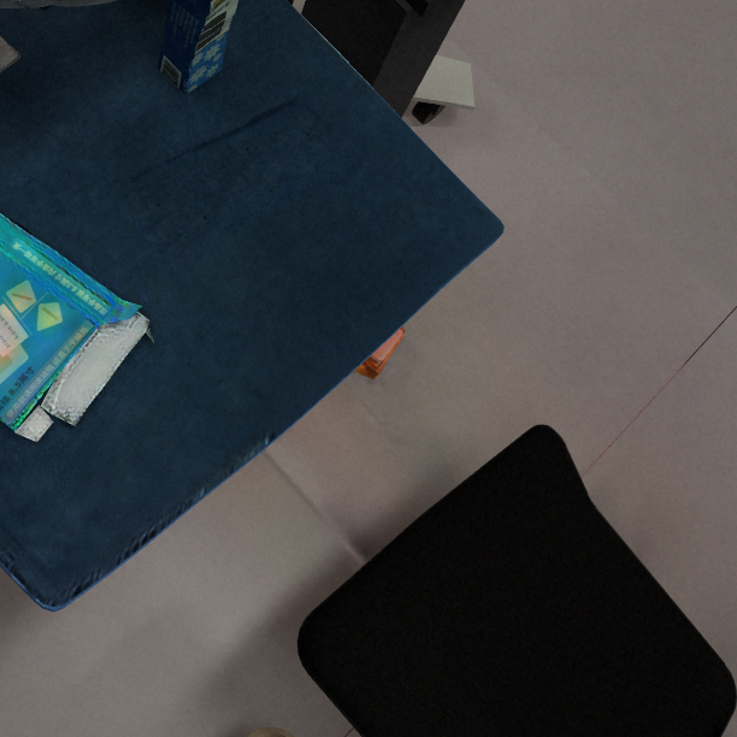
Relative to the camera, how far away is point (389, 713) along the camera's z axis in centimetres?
121.0

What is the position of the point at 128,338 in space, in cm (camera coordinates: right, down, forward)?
(-22.4, -2.8, 98.2)

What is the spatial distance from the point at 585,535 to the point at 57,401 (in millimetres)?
671

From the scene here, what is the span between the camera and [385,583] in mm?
1250

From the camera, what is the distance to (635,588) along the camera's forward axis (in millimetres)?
1325

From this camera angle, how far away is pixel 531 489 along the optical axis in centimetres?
132.9

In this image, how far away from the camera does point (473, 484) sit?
1.316 m

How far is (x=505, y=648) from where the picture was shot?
1.264 meters

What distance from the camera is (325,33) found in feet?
4.414

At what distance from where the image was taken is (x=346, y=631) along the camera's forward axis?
1.223m

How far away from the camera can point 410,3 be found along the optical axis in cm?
119.9

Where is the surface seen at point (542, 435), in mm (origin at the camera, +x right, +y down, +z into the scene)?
(211, 78, 1356)

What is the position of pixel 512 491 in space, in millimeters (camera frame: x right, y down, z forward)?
(169, 143, 1322)
